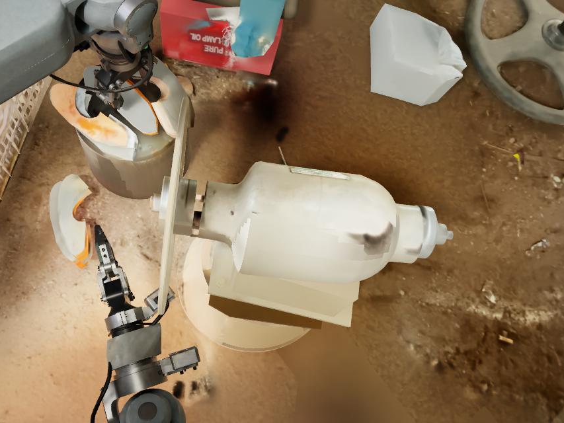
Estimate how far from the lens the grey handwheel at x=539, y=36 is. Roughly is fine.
57 inches

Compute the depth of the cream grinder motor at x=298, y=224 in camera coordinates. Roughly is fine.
28 inches

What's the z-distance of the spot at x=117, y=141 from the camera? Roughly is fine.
40 inches

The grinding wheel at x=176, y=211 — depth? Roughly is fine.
29 inches

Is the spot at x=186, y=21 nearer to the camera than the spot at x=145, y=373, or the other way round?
the spot at x=145, y=373

